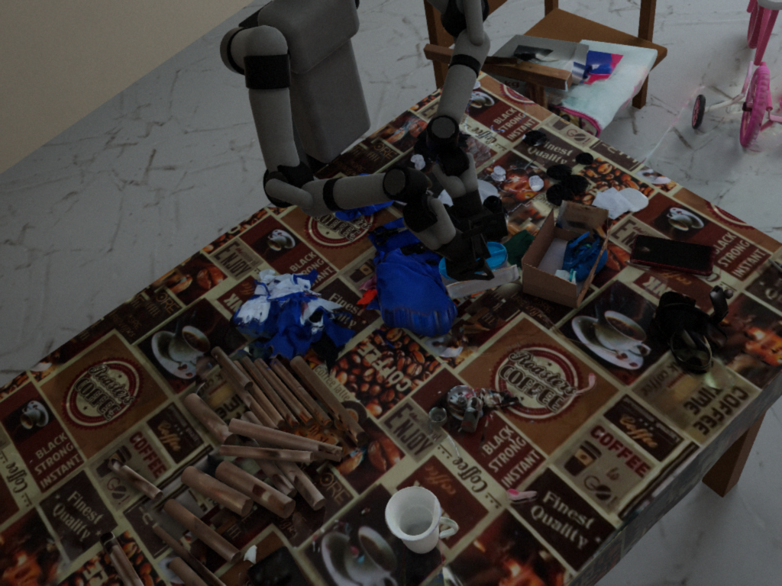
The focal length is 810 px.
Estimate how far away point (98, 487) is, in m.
1.571
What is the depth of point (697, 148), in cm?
303.5
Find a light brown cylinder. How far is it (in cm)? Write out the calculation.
Position in the image: (243, 427)
Edge pixels: (229, 424), (342, 455)
Apparent size = √((342 - 229)² + (455 - 424)²) = 117 px
True size ≈ 22.5 cm
Depth = focal length × true size / apparent size = 810 × 22.5 / 117 = 155.8 cm
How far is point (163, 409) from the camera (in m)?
1.657
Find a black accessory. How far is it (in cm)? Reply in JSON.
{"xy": [680, 326], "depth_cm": 153.4}
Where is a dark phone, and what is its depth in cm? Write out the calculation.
Position in the image: (699, 261)
Edge pixels: (633, 247), (713, 262)
Apparent size = √((713 - 633)² + (262 - 247)²) = 81 px
True size ≈ 16.0 cm
Depth = focal length × true size / apparent size = 810 × 16.0 / 81 = 160.0 cm
